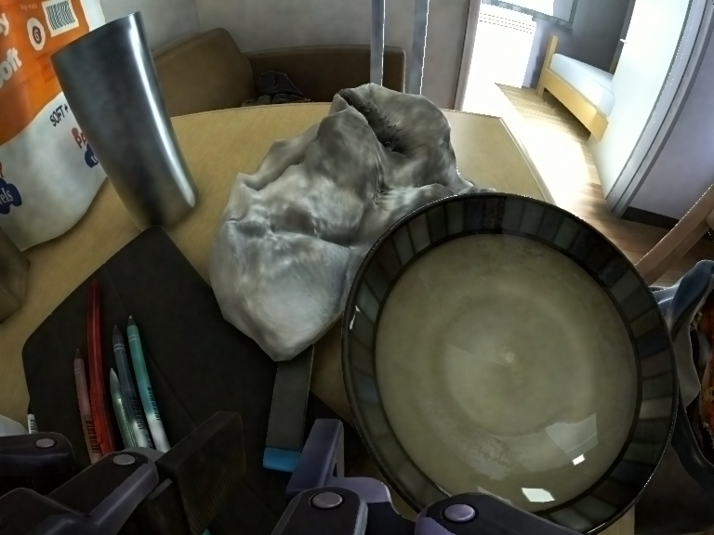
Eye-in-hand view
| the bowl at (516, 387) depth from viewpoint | 16.0 cm |
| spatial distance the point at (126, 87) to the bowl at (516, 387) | 32.6 cm |
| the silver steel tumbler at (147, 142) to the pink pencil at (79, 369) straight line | 17.6 cm |
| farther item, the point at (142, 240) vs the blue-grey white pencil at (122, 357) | the point at (142, 240) |
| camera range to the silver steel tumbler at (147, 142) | 18.9 cm |
